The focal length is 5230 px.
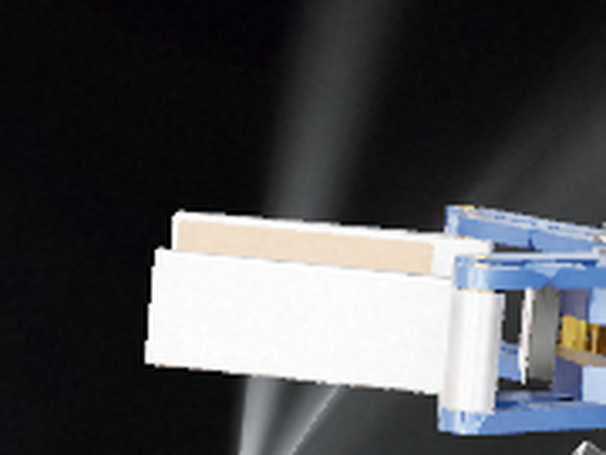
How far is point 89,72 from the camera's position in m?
1.753

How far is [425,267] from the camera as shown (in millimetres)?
1084

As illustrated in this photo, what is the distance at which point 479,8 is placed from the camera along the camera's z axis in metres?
1.798

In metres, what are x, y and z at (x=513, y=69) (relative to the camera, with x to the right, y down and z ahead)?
(0.073, -0.055, 1.822)

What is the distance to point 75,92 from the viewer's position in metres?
1.759

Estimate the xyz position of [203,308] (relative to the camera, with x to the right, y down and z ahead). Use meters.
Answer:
(-0.019, 0.015, 1.002)

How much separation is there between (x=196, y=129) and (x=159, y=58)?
31mm

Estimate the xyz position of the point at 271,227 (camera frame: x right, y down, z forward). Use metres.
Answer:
(-0.007, 0.000, 1.084)

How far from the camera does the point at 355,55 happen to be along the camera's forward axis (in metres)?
1.786

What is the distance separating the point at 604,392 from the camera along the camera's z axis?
1009 mm

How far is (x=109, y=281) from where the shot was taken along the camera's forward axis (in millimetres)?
1811

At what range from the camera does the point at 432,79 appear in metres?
1.825

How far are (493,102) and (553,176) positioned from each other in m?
0.076

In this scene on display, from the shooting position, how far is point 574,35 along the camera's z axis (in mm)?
1804
